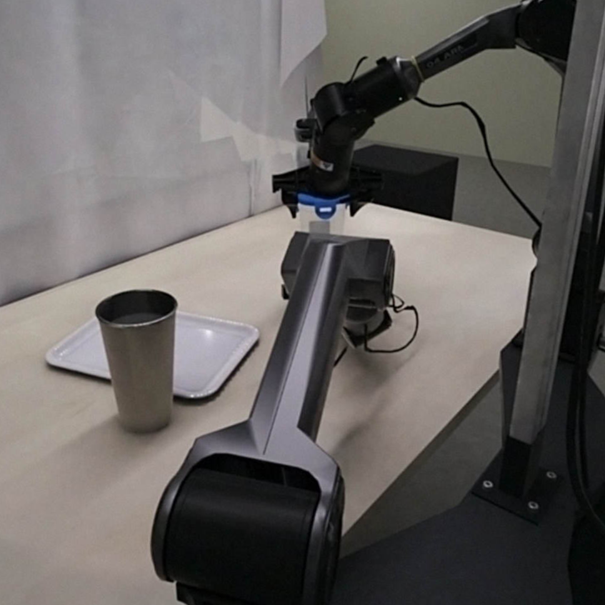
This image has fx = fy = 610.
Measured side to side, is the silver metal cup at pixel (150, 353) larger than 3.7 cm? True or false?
True.
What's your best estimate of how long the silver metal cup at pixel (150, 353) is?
Approximately 16.0 cm.
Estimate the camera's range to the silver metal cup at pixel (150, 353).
Approximately 65.4 cm.
